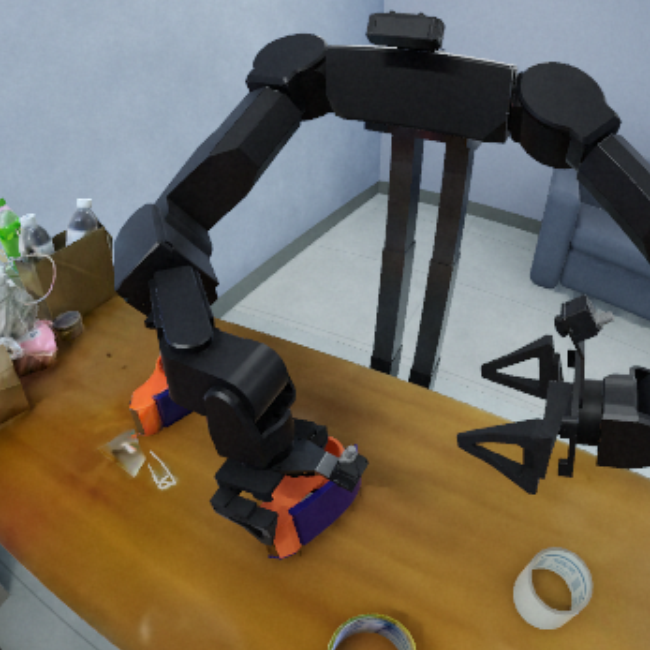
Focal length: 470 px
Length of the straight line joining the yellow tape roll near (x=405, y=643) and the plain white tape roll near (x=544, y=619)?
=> 16.4 cm.
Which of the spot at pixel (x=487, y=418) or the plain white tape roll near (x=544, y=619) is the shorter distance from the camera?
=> The plain white tape roll near (x=544, y=619).
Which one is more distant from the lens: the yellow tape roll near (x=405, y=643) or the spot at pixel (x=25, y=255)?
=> The spot at pixel (x=25, y=255).
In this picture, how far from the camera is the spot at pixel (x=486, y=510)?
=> 55.1 cm.
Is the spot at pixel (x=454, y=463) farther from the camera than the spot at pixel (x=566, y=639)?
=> Yes.
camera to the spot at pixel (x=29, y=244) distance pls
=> 76.3 cm.
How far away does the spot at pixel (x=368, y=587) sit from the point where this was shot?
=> 46.3 cm.
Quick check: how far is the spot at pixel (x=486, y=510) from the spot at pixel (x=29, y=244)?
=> 88.2 cm.
